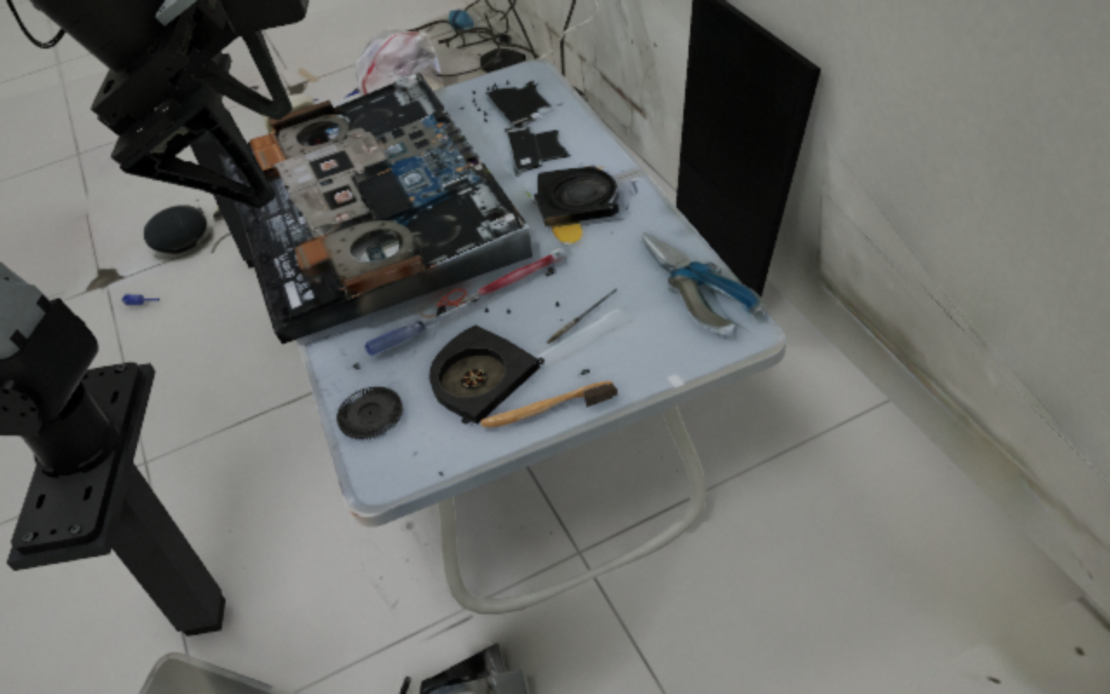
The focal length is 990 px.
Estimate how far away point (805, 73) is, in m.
1.018
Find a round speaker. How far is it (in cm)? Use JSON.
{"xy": [182, 224], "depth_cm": 152.8}
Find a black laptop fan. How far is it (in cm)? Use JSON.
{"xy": [457, 380], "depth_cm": 89.3}
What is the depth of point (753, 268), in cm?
119.8
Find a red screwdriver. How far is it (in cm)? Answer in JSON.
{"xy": [559, 254], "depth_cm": 98.6}
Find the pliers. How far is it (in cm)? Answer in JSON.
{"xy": [689, 290], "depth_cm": 92.0}
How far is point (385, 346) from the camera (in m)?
0.928
